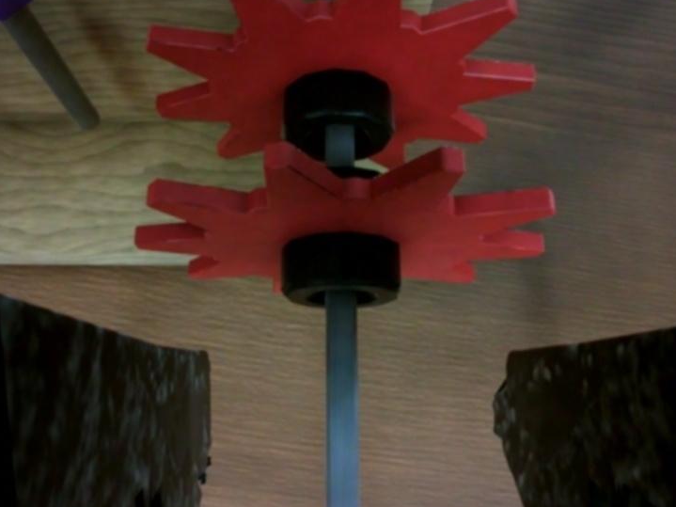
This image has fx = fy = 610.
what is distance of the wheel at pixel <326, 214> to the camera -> roughly 10.6 centimetres
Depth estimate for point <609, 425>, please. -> roughly 6.2 centimetres
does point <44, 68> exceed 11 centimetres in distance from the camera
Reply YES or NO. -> YES
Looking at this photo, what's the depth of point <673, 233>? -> roughly 20.6 centimetres
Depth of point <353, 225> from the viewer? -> roughly 11.1 centimetres
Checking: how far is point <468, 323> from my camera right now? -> roughly 19.4 centimetres
